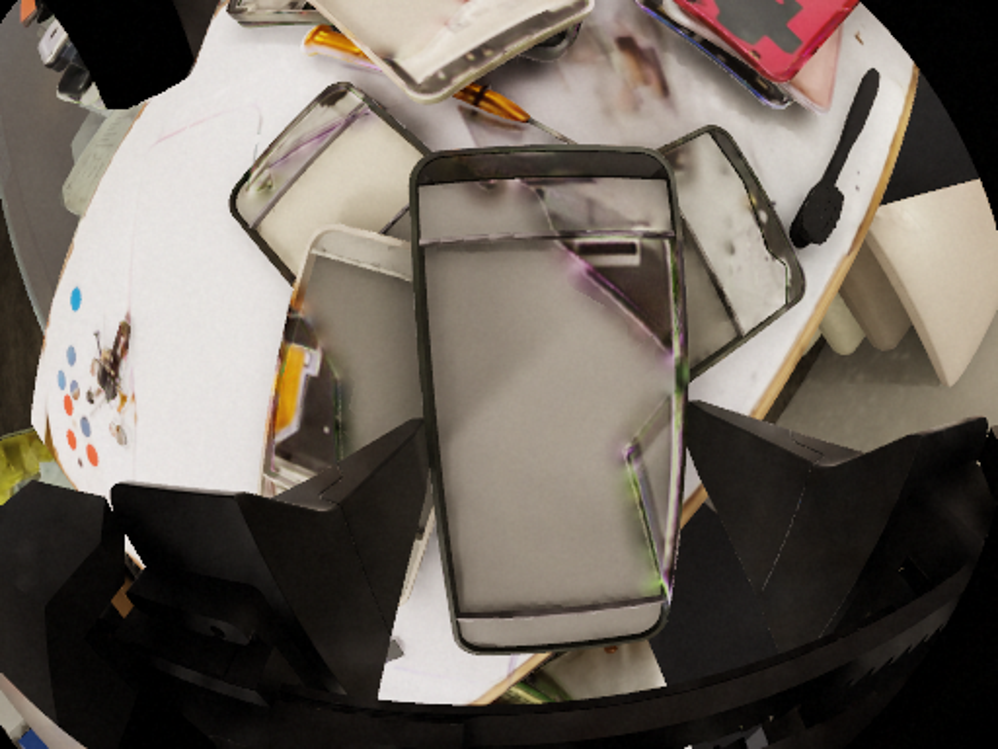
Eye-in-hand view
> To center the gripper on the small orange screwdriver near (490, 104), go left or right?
left
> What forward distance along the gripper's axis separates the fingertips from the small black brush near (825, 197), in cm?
3.3 cm along the approach axis.
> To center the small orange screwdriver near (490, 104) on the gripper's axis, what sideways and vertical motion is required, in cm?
The gripper should go 1.8 cm left and 9.7 cm up.
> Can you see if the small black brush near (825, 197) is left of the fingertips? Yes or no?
no
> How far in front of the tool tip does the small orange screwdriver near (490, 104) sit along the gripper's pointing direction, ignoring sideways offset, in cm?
4.9 cm from the fingertips.
